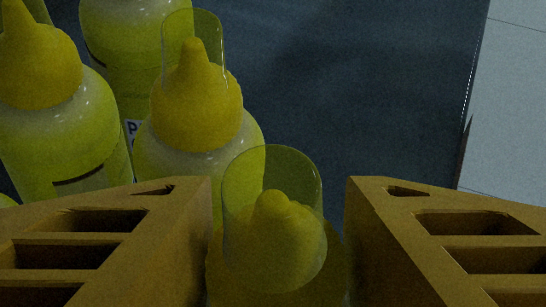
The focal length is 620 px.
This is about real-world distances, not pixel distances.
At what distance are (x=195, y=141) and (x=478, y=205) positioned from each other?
74 millimetres

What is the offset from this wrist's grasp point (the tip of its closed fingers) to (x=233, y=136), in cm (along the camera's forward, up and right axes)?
(4.3, 1.2, -0.9)

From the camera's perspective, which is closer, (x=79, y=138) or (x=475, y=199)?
(x=475, y=199)

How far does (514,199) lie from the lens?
1.338 metres

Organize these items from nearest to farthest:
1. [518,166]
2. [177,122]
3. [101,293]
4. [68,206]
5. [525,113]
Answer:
[101,293] → [68,206] → [177,122] → [518,166] → [525,113]

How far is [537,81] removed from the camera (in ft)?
5.141

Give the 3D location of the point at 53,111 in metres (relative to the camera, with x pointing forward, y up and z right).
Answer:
(0.147, 0.010, -0.052)

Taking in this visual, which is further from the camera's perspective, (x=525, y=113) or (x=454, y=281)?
(x=525, y=113)

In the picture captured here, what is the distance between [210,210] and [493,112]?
1501mm

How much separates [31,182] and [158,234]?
0.105 m

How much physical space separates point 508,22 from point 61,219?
1799 mm

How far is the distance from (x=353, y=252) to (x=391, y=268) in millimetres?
25

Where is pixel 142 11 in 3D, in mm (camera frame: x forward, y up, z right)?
(170, 39, -36)

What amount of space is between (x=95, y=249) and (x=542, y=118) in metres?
1.574

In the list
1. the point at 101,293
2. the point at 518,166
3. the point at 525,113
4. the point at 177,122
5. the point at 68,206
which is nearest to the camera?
the point at 101,293

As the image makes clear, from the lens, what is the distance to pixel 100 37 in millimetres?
174

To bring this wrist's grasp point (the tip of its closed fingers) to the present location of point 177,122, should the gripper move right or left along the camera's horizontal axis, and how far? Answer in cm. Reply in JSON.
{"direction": "left", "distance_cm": 2.1}

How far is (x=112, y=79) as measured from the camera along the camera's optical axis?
18.6cm

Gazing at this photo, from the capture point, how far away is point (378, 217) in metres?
0.072

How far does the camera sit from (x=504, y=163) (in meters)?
1.399

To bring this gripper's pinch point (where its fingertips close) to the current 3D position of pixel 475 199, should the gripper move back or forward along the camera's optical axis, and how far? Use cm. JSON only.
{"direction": "back", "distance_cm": 2.0}

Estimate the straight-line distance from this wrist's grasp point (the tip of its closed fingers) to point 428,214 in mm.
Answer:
30

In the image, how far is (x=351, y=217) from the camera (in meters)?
0.092

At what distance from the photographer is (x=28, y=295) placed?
0.053 metres

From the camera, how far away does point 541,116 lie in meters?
1.493

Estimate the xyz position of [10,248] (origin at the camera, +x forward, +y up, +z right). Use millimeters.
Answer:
(62, -9, -26)

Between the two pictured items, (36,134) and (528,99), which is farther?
(528,99)
